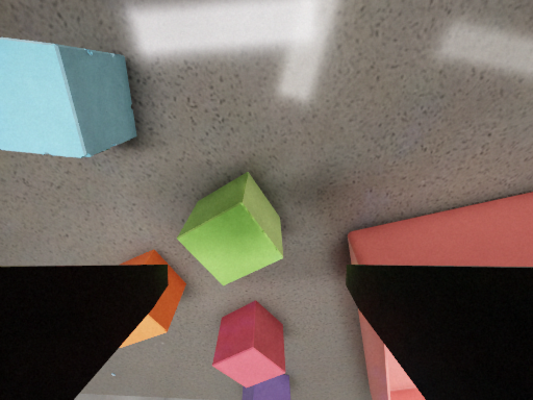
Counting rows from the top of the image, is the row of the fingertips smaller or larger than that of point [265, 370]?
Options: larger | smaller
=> smaller
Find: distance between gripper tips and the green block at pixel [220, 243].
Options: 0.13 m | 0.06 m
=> 0.06 m
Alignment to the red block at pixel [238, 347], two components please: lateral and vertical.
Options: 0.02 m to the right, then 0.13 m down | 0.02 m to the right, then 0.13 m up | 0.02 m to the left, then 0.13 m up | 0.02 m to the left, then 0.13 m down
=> 0.02 m to the left, then 0.13 m down
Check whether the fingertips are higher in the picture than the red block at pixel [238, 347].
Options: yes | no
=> yes
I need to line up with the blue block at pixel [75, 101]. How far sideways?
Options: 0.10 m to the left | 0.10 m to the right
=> 0.10 m to the left
